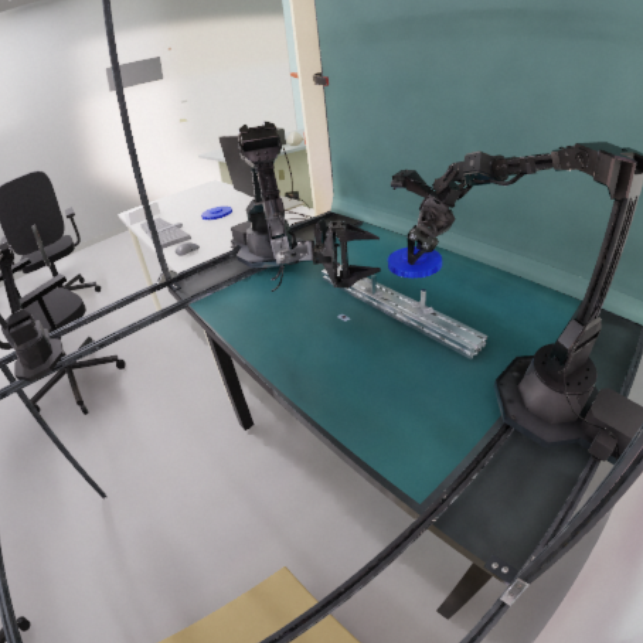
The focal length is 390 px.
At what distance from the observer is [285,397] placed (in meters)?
0.753

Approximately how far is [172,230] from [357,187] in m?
0.841

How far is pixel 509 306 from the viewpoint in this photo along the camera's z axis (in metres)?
0.900

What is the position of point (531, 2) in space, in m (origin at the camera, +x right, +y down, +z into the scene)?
(0.488, -0.716, 0.567)

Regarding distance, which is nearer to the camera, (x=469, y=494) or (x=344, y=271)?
(x=469, y=494)

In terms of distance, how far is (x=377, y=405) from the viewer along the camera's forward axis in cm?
70.8

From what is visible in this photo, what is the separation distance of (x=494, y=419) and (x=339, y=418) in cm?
28.6

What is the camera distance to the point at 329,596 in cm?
42.2

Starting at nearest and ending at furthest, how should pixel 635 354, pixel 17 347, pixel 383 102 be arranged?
pixel 635 354, pixel 17 347, pixel 383 102

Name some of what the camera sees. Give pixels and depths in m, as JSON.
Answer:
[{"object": "silver aluminium rail", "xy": [429, 325], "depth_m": 0.836}, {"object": "large blue gear", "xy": [398, 266], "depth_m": 0.808}]

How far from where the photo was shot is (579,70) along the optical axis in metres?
0.585

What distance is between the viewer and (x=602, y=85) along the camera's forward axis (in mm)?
565

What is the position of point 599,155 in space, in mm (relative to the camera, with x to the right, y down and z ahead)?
(335, -190, 345)

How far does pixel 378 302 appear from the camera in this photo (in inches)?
36.99

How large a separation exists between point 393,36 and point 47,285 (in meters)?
1.663

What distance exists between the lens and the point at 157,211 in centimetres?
186.9

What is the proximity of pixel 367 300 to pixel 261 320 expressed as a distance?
0.901 feet

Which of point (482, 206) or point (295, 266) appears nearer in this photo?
point (482, 206)
